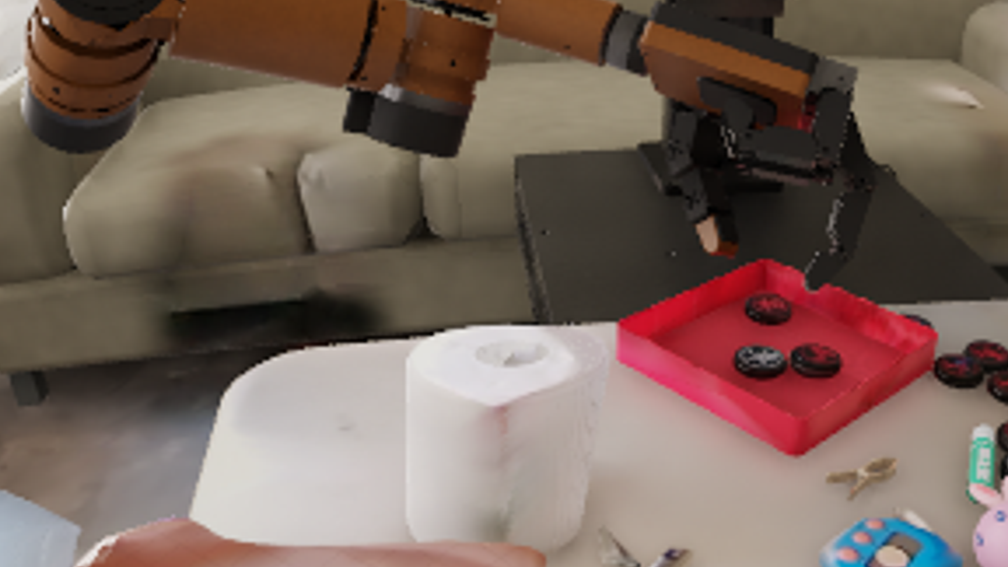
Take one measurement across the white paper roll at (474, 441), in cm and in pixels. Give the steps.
Actual size ≈ 11.3 cm
Endpoints: (406, 441), (594, 441)
Apparent size = 594 - 406 = 188 px
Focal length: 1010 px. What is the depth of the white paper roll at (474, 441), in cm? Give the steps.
Distance from the camera = focal length × actual size / apparent size = 1010 × 11.3 / 188 = 60.7 cm
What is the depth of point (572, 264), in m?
1.130
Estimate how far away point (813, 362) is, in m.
0.798
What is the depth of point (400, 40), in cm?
69.3
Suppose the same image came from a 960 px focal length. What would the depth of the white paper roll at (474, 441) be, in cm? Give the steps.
Distance from the camera = focal length × actual size / apparent size = 960 × 11.3 / 188 = 57.7 cm
